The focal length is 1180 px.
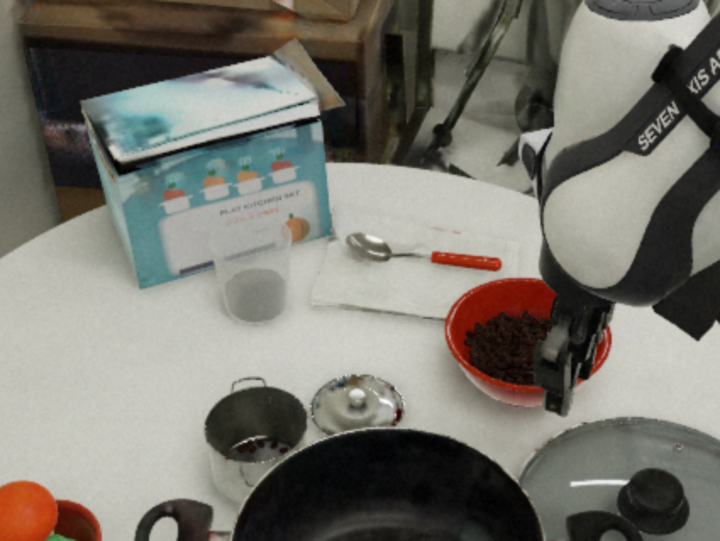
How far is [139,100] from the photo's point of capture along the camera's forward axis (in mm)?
1305

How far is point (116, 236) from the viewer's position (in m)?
1.388

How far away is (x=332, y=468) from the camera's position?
3.330 ft

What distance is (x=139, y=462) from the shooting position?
3.680ft

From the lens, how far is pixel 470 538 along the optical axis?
1.024 meters

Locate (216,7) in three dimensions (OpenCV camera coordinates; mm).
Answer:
(-221, -403, 1792)

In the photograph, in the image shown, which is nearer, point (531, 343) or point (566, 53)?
point (566, 53)

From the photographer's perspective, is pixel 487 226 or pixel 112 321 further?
pixel 487 226

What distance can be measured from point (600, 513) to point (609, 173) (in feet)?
1.245

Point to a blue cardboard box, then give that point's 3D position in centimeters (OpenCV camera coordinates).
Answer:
(260, 156), at (-10.8, -12.3, 126.7)

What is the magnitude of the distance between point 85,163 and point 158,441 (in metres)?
0.887

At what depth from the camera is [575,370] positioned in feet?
2.908

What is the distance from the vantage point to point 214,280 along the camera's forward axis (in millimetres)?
1321

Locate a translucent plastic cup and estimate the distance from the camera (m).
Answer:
(239, 246), 1.281 m

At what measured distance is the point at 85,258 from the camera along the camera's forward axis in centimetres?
135.8

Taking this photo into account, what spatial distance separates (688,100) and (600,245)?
0.332 ft

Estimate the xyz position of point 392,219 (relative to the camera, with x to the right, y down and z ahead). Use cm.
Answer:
(3.8, -6.0, 138.1)

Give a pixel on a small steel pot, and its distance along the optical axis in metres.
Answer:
[222, 438], 1.112 metres

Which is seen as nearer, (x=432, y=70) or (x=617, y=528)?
(x=617, y=528)

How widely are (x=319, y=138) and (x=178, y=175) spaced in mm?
159
